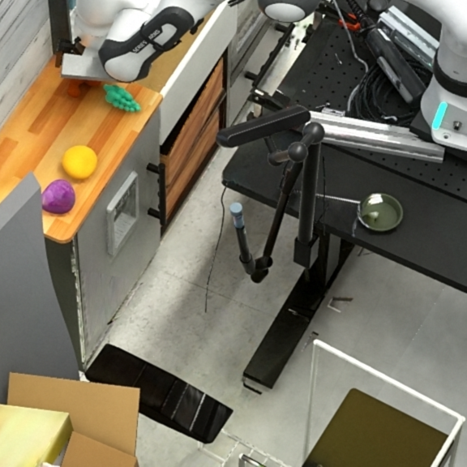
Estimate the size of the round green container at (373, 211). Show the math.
True size ≈ 8.2 cm
Edges: (357, 212), (402, 212)
Size in the image = 402 − 357 = 45 px
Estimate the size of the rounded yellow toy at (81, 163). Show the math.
True size ≈ 6.6 cm
Edges: (68, 149), (92, 174)
Size in the image = √((92 − 68)² + (174 − 149)²) = 35 px
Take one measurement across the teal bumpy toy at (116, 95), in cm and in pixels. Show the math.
True size ≈ 8.5 cm
Edges: (103, 86), (139, 111)
Size in the image = √((139 − 103)² + (111 − 86)²) = 44 px
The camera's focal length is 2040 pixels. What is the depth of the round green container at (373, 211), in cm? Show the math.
Depth = focal length × true size / size in the image = 2040 × 8.2 / 45 = 371.7 cm
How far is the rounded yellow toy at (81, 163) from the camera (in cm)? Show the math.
Depth = focal length × true size / size in the image = 2040 × 6.6 / 35 = 384.7 cm
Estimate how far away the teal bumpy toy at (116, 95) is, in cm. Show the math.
Depth = focal length × true size / size in the image = 2040 × 8.5 / 44 = 394.1 cm
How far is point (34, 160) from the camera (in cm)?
393.9
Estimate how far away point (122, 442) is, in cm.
329.3
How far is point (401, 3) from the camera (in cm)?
398.0
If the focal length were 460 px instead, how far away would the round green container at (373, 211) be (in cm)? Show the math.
Depth = focal length × true size / size in the image = 460 × 8.2 / 45 = 83.8 cm
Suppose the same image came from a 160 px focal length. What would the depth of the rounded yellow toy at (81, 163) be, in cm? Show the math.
Depth = focal length × true size / size in the image = 160 × 6.6 / 35 = 30.2 cm
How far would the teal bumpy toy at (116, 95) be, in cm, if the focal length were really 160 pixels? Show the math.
Depth = focal length × true size / size in the image = 160 × 8.5 / 44 = 30.9 cm
